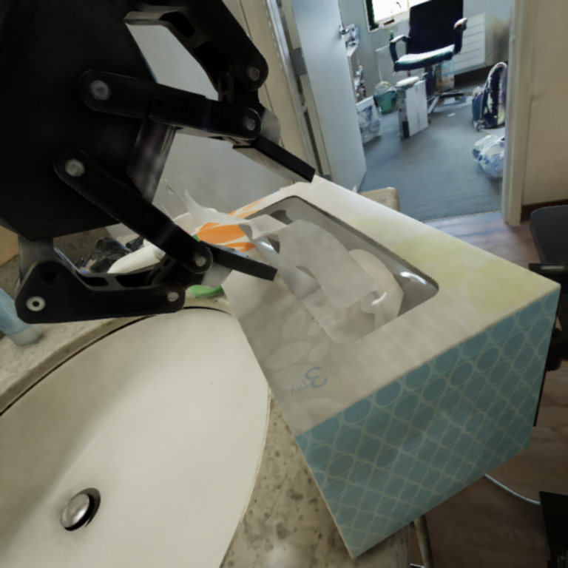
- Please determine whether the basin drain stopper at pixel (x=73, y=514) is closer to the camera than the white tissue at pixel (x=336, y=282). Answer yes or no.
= no
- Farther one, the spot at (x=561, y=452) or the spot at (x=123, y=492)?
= spot at (x=561, y=452)
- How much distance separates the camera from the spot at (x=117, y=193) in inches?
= 4.9
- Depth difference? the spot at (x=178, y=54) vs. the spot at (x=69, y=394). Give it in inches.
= 21.6
